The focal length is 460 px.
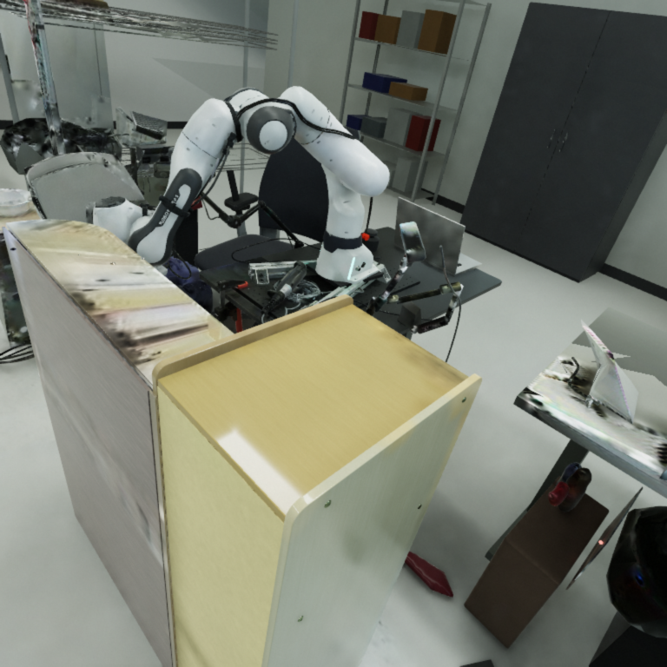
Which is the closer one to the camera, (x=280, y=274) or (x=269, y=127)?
(x=269, y=127)

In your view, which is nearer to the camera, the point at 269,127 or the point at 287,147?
the point at 269,127

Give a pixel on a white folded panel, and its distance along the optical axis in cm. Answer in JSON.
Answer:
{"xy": [621, 392], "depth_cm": 104.9}

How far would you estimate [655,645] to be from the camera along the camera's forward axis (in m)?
1.179

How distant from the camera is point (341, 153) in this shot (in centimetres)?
122.1

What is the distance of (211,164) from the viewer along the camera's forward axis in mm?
1093

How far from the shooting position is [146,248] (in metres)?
1.086

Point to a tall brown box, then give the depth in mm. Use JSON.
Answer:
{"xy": [527, 570], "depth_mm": 1212}

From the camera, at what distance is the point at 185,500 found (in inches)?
26.55

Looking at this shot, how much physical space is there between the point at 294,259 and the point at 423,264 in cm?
51.9

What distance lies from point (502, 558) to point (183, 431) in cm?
105.9

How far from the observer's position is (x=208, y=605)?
2.483 ft

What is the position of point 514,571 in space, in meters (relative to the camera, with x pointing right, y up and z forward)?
(0.489, -0.643, 1.246)

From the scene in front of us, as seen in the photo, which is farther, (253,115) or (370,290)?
(370,290)

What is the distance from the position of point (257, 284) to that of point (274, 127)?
52.0 cm

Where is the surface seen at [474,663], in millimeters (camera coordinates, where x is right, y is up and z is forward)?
(398, -930, 1303)

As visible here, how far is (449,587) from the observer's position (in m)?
1.460

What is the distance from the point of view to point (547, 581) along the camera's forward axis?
117.6 centimetres

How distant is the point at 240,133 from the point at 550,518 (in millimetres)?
1324
